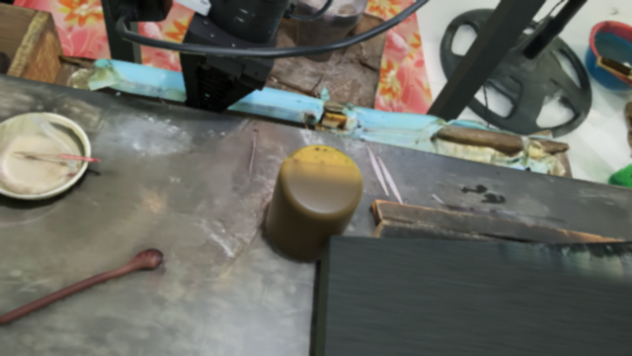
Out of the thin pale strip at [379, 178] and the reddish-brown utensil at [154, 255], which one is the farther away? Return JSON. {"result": "thin pale strip"}
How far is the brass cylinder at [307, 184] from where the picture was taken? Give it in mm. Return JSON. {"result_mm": 325}
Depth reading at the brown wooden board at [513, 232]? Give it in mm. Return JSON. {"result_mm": 407}
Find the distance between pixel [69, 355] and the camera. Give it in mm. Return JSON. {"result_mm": 317}
